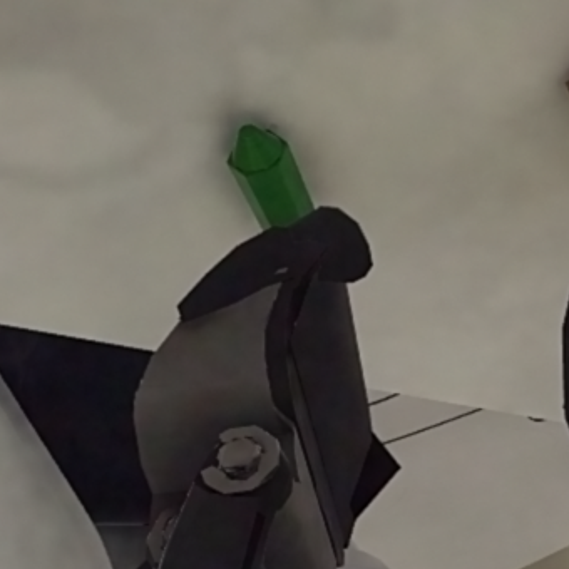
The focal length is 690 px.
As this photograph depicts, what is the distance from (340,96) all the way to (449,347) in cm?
17.1

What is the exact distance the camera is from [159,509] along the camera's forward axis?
9.6 cm

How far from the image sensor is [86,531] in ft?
1.39

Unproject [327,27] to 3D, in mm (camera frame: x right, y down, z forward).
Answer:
(12, -67, 180)

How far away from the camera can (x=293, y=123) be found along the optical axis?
0.20m

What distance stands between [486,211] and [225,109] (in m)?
0.11

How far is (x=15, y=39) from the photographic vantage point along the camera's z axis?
0.569ft

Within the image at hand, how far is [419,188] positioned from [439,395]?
174mm

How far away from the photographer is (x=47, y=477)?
18.64 inches

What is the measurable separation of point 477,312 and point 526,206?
7.1 centimetres

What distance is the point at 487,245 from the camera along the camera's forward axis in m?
0.27

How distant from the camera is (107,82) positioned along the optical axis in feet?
0.61

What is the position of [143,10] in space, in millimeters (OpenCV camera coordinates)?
(-32, -65, 171)

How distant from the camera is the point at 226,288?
94 millimetres

